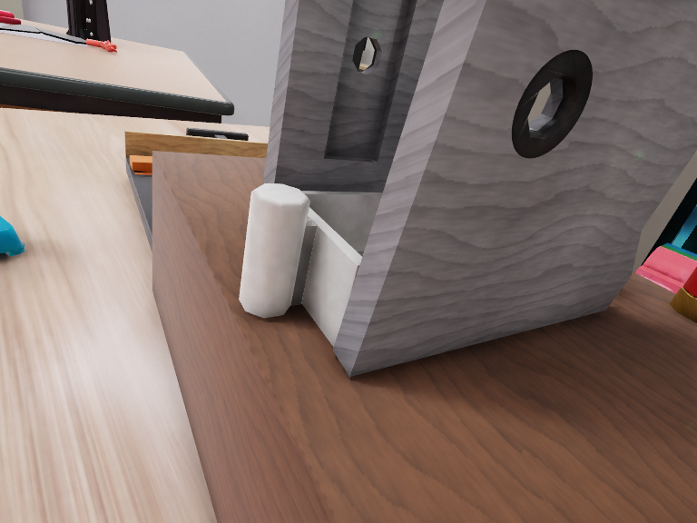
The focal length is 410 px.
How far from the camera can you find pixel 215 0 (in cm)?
175.1

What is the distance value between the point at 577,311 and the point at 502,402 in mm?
57

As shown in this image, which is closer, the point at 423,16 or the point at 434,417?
the point at 434,417

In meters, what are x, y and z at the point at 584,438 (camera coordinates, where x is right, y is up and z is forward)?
(0.050, -0.038, 0.088)

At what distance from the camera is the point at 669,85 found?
84 millimetres

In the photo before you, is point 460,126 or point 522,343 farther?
point 522,343

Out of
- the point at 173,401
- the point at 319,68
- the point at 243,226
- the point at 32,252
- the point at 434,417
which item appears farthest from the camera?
the point at 32,252

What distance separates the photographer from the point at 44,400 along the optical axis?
15.5cm

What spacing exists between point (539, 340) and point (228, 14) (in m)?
2.096

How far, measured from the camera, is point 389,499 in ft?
0.218

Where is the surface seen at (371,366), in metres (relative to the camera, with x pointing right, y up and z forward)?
(0.005, -0.023, 0.089)

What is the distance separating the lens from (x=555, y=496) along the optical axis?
2.91 inches

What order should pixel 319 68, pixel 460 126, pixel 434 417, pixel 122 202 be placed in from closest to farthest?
pixel 460 126, pixel 434 417, pixel 319 68, pixel 122 202

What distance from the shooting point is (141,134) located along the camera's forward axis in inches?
13.44

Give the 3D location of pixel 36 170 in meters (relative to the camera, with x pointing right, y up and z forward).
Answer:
(-0.248, 0.072, 0.328)

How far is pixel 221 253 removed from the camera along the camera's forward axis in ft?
0.402

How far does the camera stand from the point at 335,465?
0.070 meters

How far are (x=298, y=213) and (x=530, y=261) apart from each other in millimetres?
55

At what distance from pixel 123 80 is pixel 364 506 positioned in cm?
73.3

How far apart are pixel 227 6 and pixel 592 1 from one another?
2.104 meters

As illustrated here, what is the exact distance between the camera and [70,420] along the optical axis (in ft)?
0.494

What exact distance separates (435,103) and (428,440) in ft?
0.197
